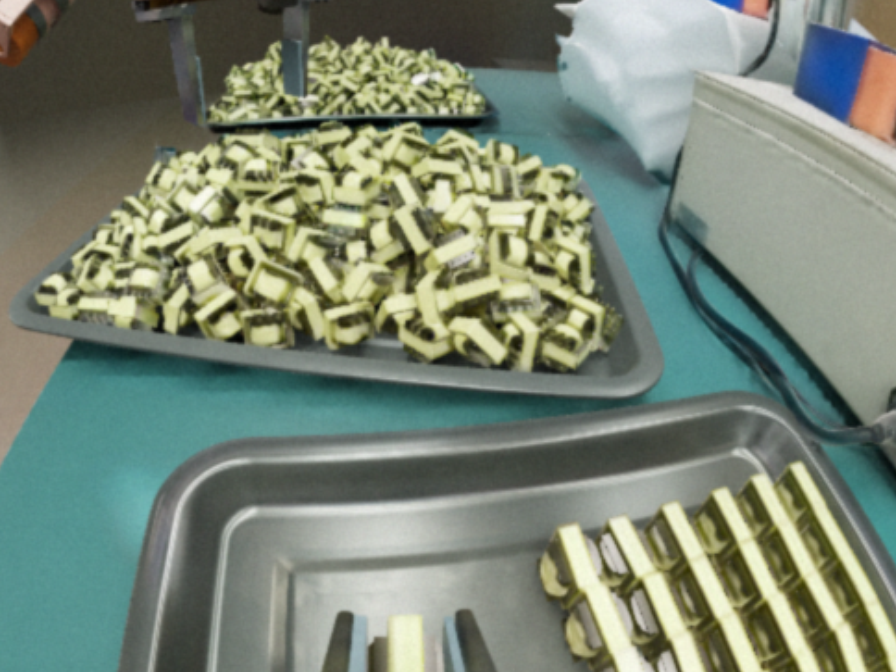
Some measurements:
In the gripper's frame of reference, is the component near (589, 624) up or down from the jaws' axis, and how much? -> 0.8 in down.
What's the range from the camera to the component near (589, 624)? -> 5.2 in.
